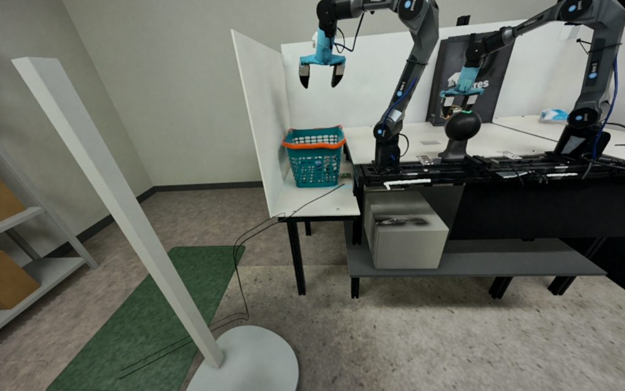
Question: To pick up the teal basket, how wide is it across?
Answer: From the image, the width of the teal basket is estimated at 216 mm.

Question: Judging by the image, how wide do you think the pale storage box at x=417, y=244 is?
Answer: Edge to edge, the pale storage box at x=417, y=244 spans 329 mm.

Question: depth check: the white floor stand vs the round black ball, which is farther
Answer: Of the white floor stand and the round black ball, the one farther from the camera is the white floor stand.

